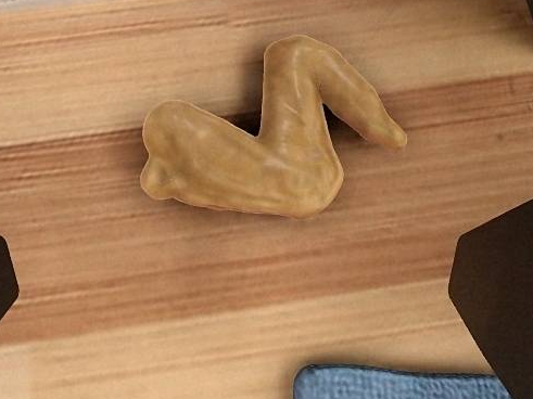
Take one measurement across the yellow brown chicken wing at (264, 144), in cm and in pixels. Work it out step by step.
Physical size ≈ 6.8 cm
Opposite edges: (162, 199), (373, 87)
Size in the image = √((373 - 162)² + (199 - 87)²) = 239 px
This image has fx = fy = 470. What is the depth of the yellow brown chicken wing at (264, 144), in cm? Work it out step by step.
Depth = focal length · physical size / size in the image = 470 · 6.8 / 239 = 13.4 cm
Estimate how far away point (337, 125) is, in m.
0.148
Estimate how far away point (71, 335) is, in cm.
13.1
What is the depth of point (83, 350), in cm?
13.0
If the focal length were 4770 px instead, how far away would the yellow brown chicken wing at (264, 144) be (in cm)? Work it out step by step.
Depth = focal length · physical size / size in the image = 4770 · 6.8 / 239 = 135.7 cm
